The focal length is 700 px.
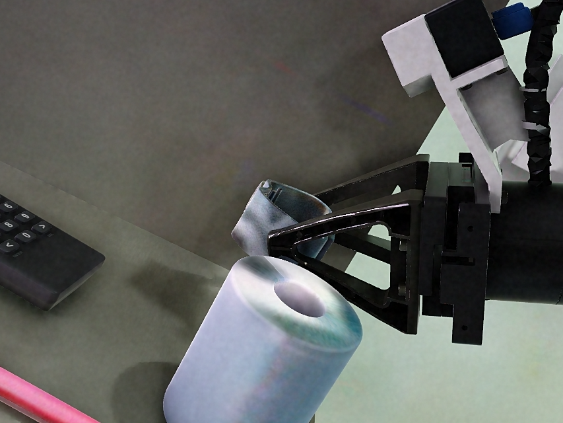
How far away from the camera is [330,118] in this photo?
1.240 ft

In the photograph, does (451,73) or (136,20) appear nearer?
(451,73)

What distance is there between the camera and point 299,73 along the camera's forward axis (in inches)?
14.58

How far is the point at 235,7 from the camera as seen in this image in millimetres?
360

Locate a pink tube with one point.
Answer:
(59, 410)

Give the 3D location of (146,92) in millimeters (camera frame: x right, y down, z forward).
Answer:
(-73, -64, 380)

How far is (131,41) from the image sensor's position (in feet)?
1.214

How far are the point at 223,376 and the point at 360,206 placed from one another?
3.93 inches

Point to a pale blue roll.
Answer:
(283, 363)

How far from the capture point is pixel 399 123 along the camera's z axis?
1.235 feet

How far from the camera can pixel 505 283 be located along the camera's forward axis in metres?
0.312

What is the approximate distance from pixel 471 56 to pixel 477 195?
0.194ft

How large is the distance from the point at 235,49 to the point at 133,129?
0.237 ft

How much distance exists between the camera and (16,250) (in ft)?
0.992

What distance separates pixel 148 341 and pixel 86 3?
176 mm

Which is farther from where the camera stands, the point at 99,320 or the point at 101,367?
the point at 99,320

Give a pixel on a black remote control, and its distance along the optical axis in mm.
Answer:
(32, 271), 294 mm

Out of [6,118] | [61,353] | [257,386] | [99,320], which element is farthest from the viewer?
[6,118]

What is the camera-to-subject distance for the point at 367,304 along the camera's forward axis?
1.059ft

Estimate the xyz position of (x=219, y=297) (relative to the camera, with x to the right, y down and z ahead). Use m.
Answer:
(-0.024, 0.033, 0.270)
